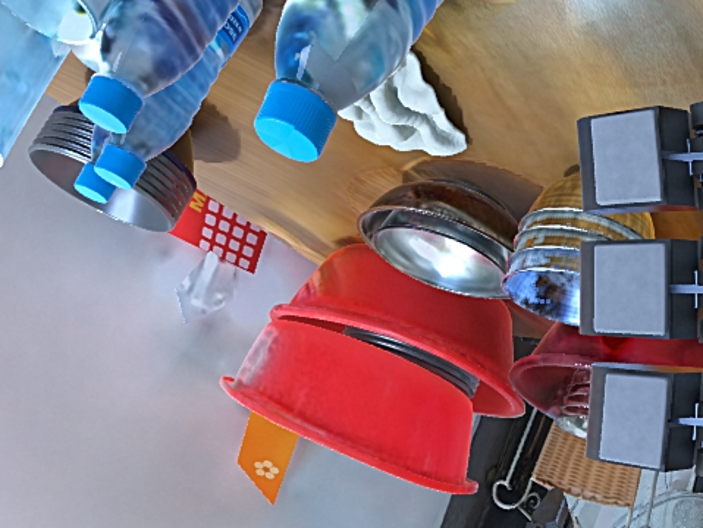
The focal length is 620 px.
**the depth at point (x=523, y=263)?
A) 2171mm
B) 4767mm
C) 988mm
D) 450mm**
D) 450mm

**depth check: the water bottle at (x=146, y=16) beyond point (x=699, y=172)?
A) No
B) Yes**
B) Yes

**Of the red basin at (x=419, y=407) and point (x=194, y=21), which lies nearer to the camera?
A) the red basin at (x=419, y=407)
B) point (x=194, y=21)**
B) point (x=194, y=21)

